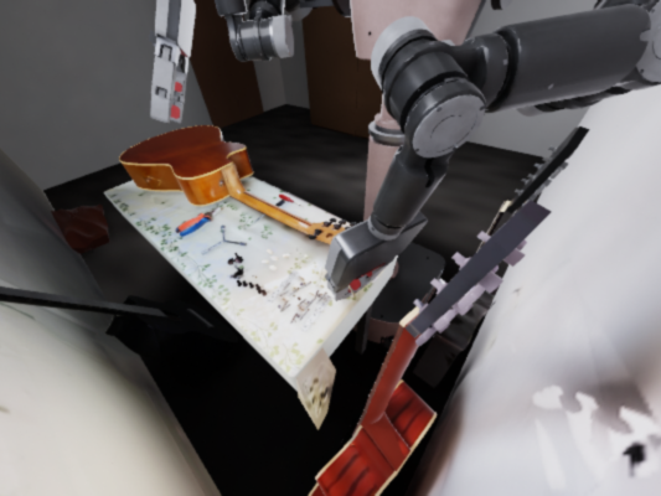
1. how far is the wooden guitar @ (168, 159) from the red guitar @ (408, 417) in real life
A rough figure will do.
That's roughly 1.05 m.
2. Now find how far the surface at (561, 36) is from the surface at (387, 138). A rough figure will do.
It comes to 0.49 m.
3. Pick the nearer of the wooden guitar @ (168, 159) and the red guitar @ (408, 417).
Closer: the red guitar
4. The surface at (253, 389) vs the surface at (387, 138): is the first one farther from the camera?
Yes.
5. How far apart, point to point, are the surface at (408, 253) and the surface at (205, 411)? A rough figure will do.
The distance is about 1.11 m.
6. how much further is the surface at (408, 253) than the surface at (185, 149) from the cam
A rough figure will do.
That's about 0.31 m.
7. Estimate how far from the lens the surface at (561, 36) is. A rough figure will do.
The surface at (561, 36) sits about 0.20 m away.
8. How much is the distance from the surface at (185, 149) to the surface at (253, 389)? A rough figure will do.
I'd say 1.00 m.
